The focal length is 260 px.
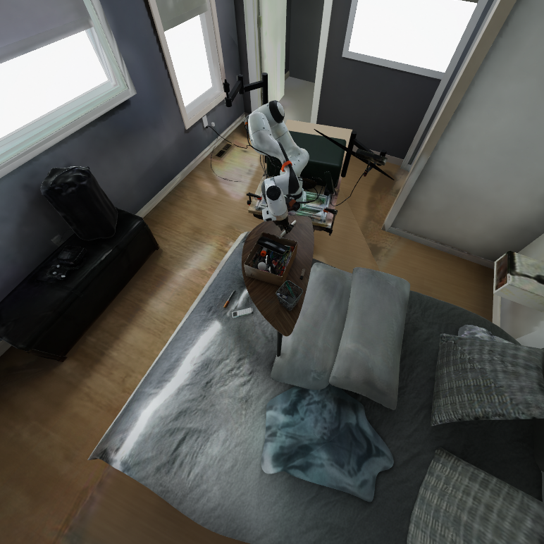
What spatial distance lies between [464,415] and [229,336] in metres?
1.300

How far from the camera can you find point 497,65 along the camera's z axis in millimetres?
1428

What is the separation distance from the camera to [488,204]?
204.5 cm

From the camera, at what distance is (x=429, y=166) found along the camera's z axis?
2043 mm

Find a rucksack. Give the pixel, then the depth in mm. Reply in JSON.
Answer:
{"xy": [84, 194], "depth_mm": 1868}

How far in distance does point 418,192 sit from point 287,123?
1.365m

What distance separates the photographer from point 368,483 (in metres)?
1.275

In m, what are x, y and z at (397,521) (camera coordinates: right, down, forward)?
(0.592, 1.156, 1.217)

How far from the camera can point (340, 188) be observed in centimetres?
310.6

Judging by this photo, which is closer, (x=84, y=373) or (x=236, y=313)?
(x=236, y=313)

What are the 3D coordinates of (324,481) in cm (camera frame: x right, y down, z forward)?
(26.0, 98.7, 125.9)

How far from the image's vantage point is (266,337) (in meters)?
1.693

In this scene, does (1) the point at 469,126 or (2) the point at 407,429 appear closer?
(2) the point at 407,429

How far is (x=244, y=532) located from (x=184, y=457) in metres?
0.431

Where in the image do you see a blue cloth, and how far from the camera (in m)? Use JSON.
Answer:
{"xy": [291, 422], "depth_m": 1.409}

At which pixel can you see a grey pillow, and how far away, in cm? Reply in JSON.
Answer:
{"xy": [356, 369], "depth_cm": 137.0}

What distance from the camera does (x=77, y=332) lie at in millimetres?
2158

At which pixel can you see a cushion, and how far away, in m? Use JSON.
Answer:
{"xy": [466, 524], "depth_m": 1.052}

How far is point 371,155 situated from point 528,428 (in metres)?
1.736

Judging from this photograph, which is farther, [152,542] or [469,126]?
[469,126]

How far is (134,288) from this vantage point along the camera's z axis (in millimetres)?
2459

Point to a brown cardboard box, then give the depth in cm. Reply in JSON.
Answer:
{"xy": [275, 277], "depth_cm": 128.7}
